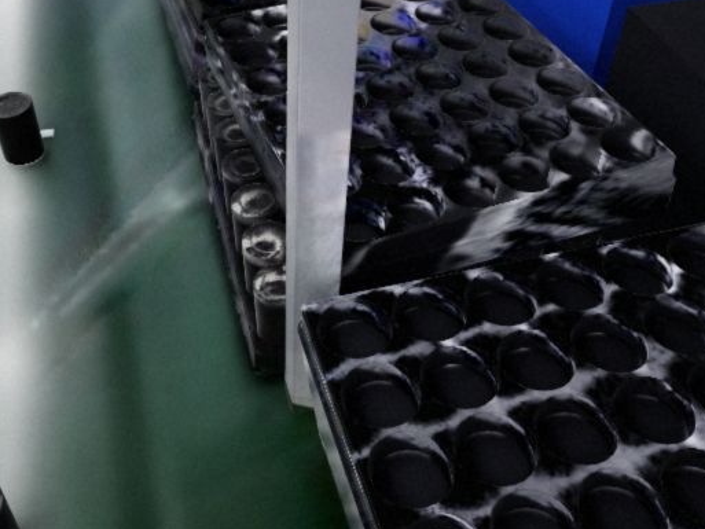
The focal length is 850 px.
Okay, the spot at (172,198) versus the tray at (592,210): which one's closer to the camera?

tray at (592,210)

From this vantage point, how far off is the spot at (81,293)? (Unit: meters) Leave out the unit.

1.041

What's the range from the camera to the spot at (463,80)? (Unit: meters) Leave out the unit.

1.094

